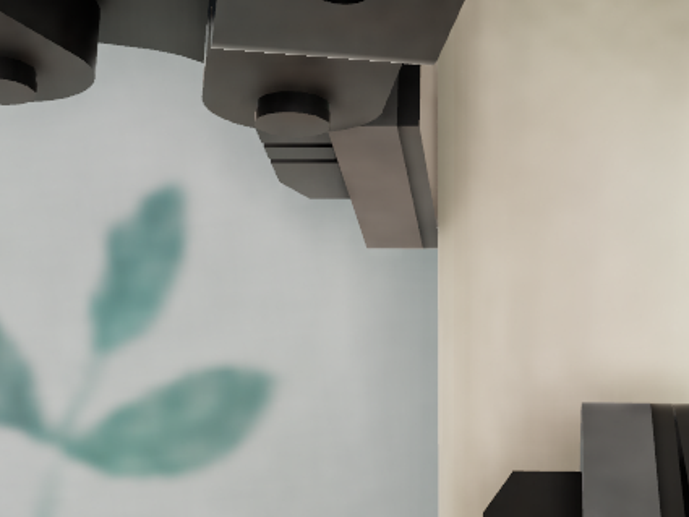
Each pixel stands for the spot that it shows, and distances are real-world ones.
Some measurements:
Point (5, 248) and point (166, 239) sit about 1.8 cm from each other.
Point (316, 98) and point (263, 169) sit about 8.2 cm from each other.
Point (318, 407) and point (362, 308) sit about 1.3 cm from each other.
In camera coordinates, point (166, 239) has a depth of 19.6 cm.
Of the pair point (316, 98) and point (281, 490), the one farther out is point (281, 490).
